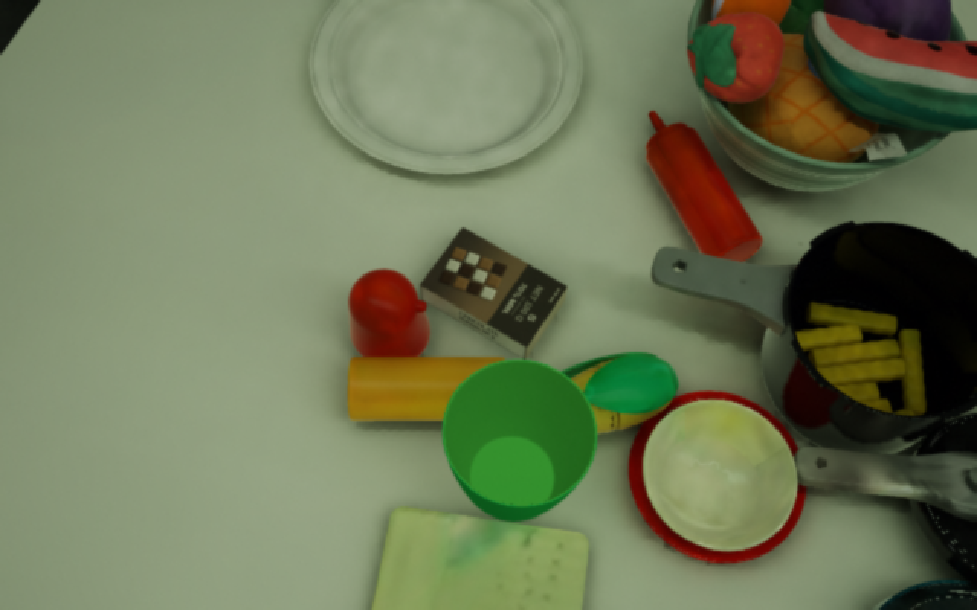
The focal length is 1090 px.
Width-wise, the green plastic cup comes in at 8 cm.
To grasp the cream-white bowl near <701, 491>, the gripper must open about 8 cm.
